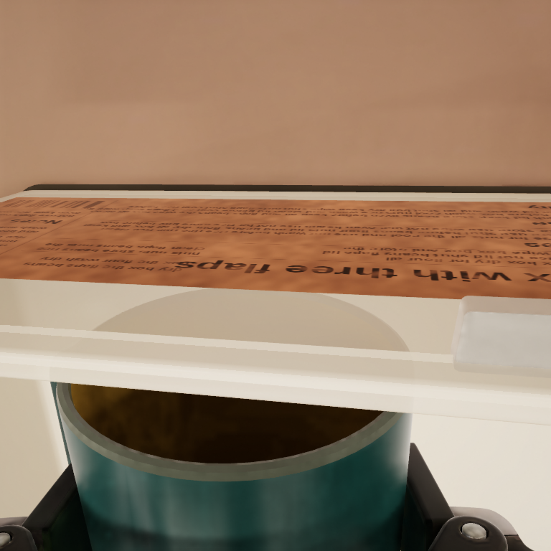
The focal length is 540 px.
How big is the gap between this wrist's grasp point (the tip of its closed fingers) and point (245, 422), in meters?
0.017

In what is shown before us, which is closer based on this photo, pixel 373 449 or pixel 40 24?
pixel 373 449

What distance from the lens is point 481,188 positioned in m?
0.144

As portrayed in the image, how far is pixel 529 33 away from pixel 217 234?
90mm

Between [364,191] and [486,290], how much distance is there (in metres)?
0.078

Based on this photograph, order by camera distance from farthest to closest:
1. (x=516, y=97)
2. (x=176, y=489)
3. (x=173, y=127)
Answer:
(x=173, y=127)
(x=516, y=97)
(x=176, y=489)

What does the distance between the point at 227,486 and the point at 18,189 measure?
0.129 metres

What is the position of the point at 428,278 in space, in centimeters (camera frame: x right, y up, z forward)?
(2.3, 0.0, 8.1)

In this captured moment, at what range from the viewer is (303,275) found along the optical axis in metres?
0.084

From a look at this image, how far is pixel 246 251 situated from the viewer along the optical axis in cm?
9.7

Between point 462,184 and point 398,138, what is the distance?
2.1 centimetres

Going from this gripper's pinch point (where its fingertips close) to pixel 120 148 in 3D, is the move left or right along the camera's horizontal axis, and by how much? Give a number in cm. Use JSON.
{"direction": "left", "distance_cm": 3.9}

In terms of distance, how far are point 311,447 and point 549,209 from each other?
0.324 feet

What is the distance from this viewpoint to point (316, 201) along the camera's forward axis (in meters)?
0.135

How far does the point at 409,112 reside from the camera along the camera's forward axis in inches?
5.54

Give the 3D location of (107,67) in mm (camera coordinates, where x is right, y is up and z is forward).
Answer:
(-48, 59, 152)

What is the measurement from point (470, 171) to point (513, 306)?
102mm

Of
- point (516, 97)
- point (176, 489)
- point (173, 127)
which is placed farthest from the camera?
point (173, 127)

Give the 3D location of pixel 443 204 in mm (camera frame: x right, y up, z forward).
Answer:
(40, 17, 127)

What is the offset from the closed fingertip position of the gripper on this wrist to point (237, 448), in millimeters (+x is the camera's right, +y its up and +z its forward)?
(-6, -2, 18)

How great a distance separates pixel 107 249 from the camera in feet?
0.332

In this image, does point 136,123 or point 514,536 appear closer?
point 514,536

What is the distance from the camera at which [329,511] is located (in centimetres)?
9.5

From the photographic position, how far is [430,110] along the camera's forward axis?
0.139m

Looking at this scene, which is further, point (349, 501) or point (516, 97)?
point (516, 97)

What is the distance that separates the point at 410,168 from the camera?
0.480 feet
